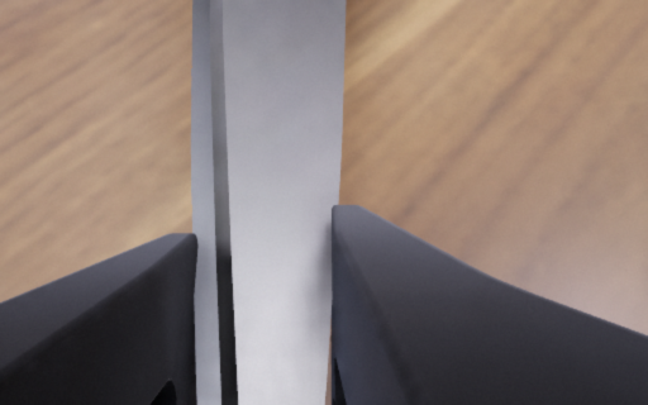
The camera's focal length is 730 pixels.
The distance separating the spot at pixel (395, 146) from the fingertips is 0.08 meters.
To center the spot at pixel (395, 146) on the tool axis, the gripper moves 0.02 meters to the right and 0.02 meters down.
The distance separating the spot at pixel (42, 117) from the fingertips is 0.10 meters.
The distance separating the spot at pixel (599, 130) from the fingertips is 0.10 meters.
